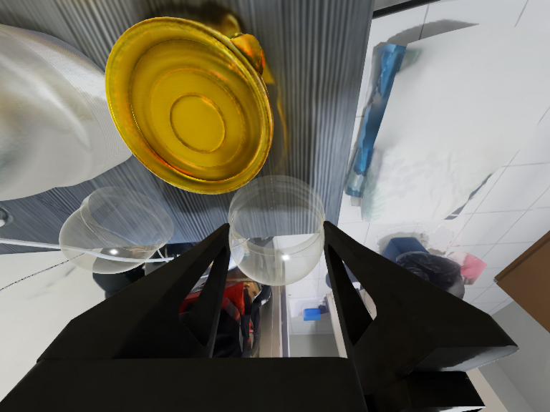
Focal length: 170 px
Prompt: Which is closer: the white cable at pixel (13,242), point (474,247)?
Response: The white cable at pixel (13,242).

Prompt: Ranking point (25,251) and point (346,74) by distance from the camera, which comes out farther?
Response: Point (25,251).

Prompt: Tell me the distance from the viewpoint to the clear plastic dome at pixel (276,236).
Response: 84 millimetres.

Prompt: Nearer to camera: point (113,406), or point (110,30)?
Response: Point (113,406).

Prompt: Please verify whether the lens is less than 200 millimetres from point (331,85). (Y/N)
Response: Y.

